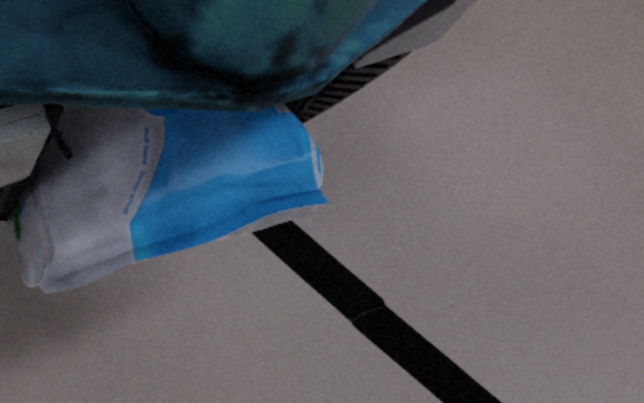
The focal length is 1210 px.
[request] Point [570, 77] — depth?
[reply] Point [570, 77] appears at a camera distance of 61.8 centimeters.
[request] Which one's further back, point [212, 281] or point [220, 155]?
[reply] Of the two, point [212, 281] and point [220, 155], the farther is point [212, 281].
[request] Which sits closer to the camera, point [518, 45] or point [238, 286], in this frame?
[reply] Of point [518, 45] and point [238, 286], the shallower in depth is point [238, 286].
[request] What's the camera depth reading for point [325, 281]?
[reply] From the viewpoint of this photo, point [325, 281] is 49.6 centimeters away.
